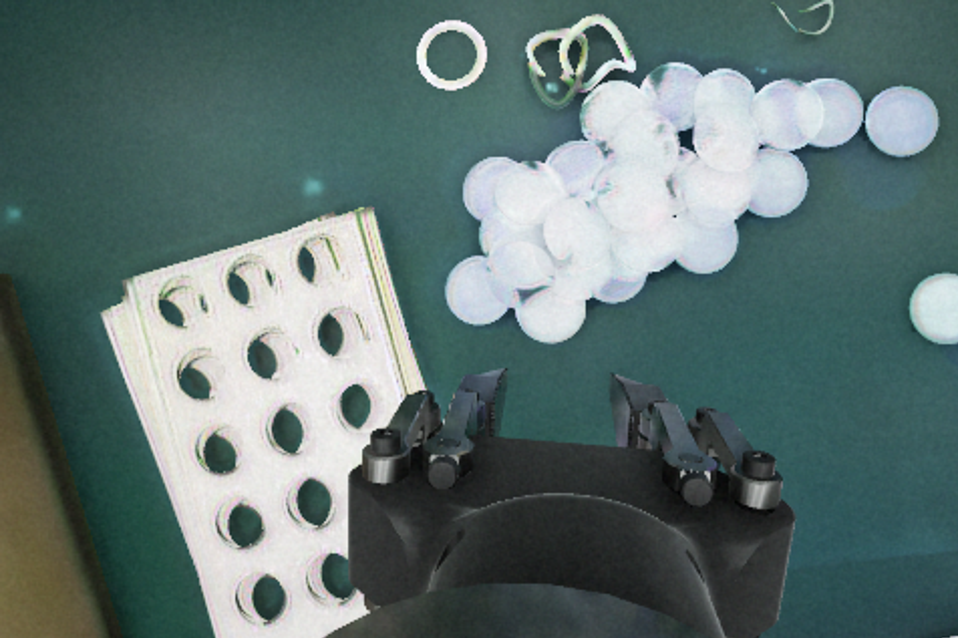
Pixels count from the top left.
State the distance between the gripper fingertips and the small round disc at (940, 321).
18 centimeters
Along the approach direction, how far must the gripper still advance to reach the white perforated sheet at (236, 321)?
4 centimeters
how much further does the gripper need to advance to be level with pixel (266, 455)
2 centimeters
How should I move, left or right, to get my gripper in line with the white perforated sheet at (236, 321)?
left
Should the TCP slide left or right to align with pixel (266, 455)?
left
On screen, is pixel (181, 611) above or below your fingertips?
below
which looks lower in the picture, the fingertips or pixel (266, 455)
pixel (266, 455)
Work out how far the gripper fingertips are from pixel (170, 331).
19 centimeters
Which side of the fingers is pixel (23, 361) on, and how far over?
left 25 centimeters
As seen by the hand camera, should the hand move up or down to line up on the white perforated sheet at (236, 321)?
up
